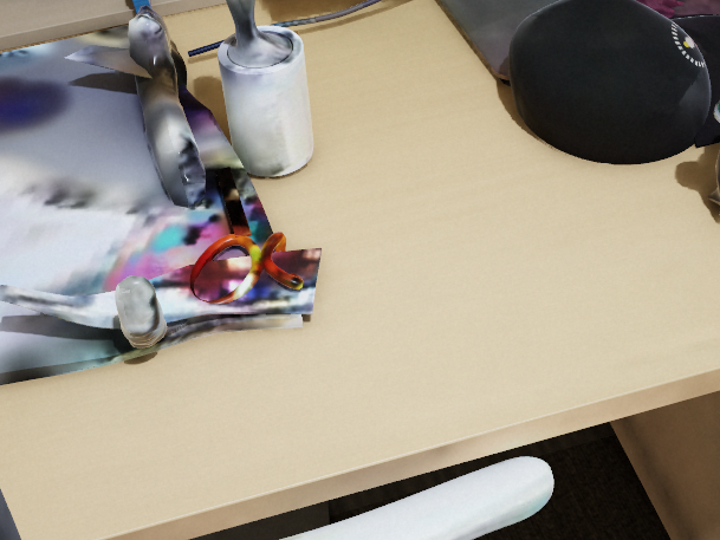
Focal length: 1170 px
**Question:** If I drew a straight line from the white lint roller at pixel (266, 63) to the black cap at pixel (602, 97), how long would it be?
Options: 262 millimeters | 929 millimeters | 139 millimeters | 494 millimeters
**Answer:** 262 millimeters

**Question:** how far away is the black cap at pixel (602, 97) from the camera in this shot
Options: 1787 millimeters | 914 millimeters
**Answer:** 914 millimeters

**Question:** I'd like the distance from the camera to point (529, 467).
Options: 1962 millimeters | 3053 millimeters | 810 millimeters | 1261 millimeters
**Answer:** 810 millimeters

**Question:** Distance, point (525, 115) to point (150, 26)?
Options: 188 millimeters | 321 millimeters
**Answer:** 321 millimeters

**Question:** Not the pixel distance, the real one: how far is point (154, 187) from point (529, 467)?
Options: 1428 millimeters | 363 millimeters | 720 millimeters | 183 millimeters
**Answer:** 363 millimeters

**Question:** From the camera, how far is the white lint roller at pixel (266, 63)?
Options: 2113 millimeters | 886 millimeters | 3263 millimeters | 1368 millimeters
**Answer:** 886 millimeters

